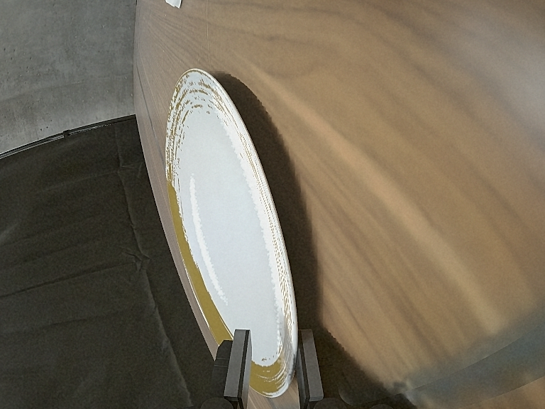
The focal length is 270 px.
Say which is nearer to the lens: the white plate @ (216, 194) or the spot at (155, 228).
Answer:
the white plate @ (216, 194)
Say which is nearer to the lens: the spot at (124, 346) or the spot at (132, 199).
Answer:
the spot at (124, 346)
Say which is nearer to the lens: the spot at (79, 378) or the spot at (130, 252).
Answer:
the spot at (79, 378)
